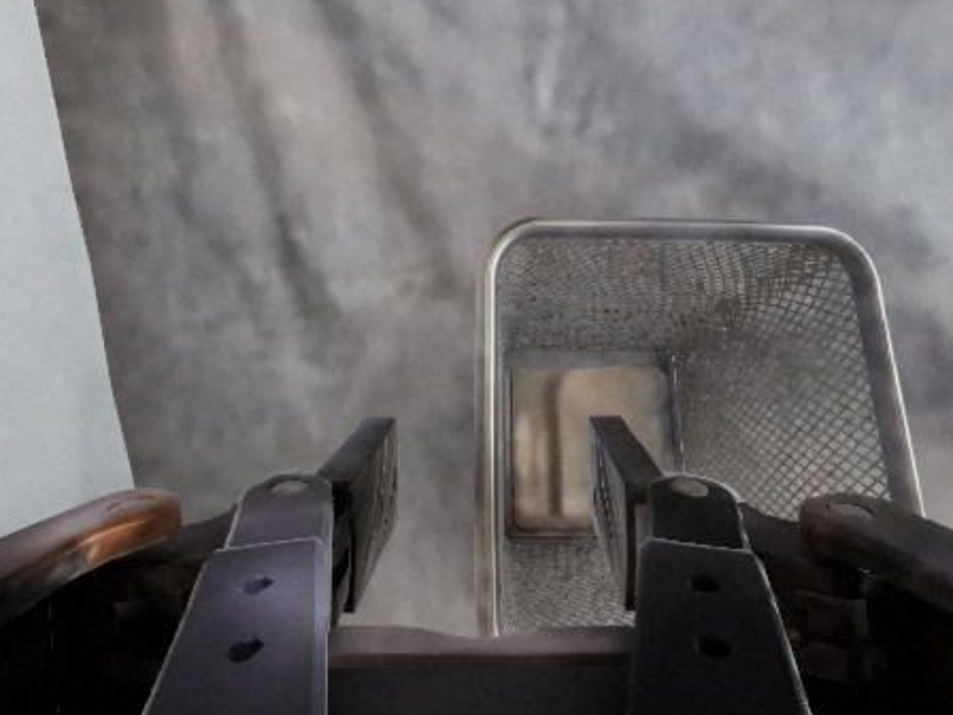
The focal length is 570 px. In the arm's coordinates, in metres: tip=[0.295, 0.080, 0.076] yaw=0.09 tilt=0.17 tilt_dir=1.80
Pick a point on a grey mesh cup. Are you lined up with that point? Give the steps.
Grey mesh cup: at (524, 424)
Where the gripper would land: (500, 427)
Error right in the picture ≈ 0.009 m
Error up in the picture ≈ -0.006 m
Picture right, in the arm's axes = (cos(yaw), sin(yaw)) = (cos(0.09), sin(0.09)) = (0.996, 0.090)
Picture up, in the arm's axes = (-sin(yaw), cos(yaw)) = (-0.090, 0.996)
Move = error right × picture right + error up × picture up = 0.009 × (0.996, 0.090) + (-0.006) × (-0.090, 0.996) = (0.010, -0.005) m
Target = tip + move = (0.295, 0.080) + (0.010, -0.005) = (0.305, 0.075) m
Length of the move = √(0.010² + (-0.005)²) = 0.011 m
Lined up (within 0.02 m)? 0.011 < 0.02, so yes
